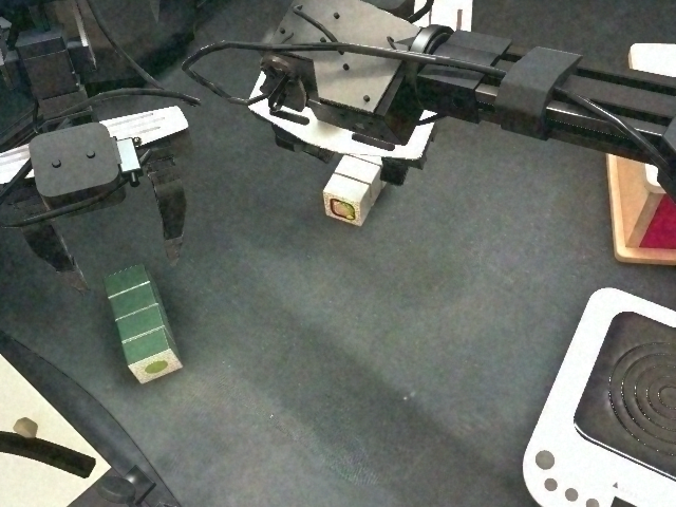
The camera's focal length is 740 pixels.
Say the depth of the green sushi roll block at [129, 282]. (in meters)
Maybe 0.614 metres.
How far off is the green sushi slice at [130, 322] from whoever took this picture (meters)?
That's 0.593 metres.
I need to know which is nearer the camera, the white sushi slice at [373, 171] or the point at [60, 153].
The point at [60, 153] is closest.
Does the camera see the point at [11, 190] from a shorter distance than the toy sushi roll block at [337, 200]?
yes
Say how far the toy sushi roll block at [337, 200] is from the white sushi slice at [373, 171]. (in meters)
Looks like 0.041 metres.
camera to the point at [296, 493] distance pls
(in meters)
I'd estimate 0.549 metres.
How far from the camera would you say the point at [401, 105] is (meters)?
The camera is 0.408 metres from the point at [401, 105].
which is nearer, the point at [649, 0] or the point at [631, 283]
The point at [631, 283].
